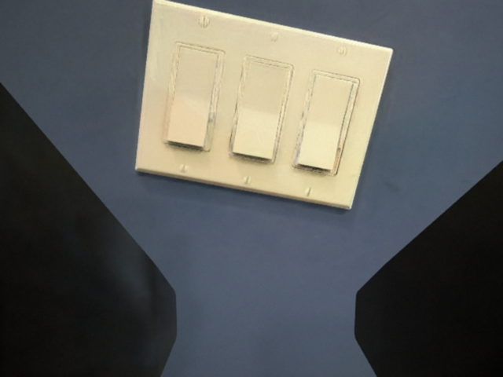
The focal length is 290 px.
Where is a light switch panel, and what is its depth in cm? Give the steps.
Position in the image: (167, 31)
Endpoints: (143, 84), (371, 129)
Apparent span = sqrt((371 - 143)**2 + (129 - 84)**2) = 232 px
Actual span ~ 15.9 cm
Depth = focal length * actual span / apparent span = 290 * 15.9 / 232 = 19.9 cm
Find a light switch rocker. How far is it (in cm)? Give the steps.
Position in the image: (328, 101)
Endpoints: (314, 167), (334, 78)
Apparent span = sqrt((334 - 314)**2 + (167 - 78)**2) = 91 px
Actual span ~ 6.0 cm
Depth = focal length * actual span / apparent span = 290 * 6.0 / 91 = 19.1 cm
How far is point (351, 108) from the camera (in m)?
0.199
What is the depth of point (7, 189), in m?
0.024
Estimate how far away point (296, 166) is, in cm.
20.6
